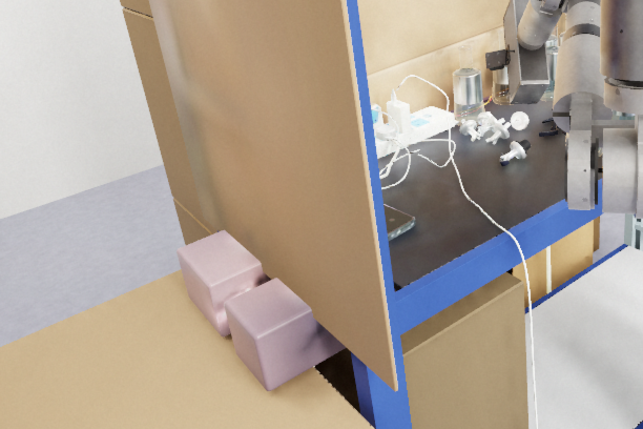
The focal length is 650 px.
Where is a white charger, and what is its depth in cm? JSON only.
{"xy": [399, 110], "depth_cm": 117.3}
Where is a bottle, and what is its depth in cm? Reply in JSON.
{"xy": [462, 84], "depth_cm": 124.3}
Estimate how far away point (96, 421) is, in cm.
80.1
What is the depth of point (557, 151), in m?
1.127
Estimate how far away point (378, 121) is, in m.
1.199
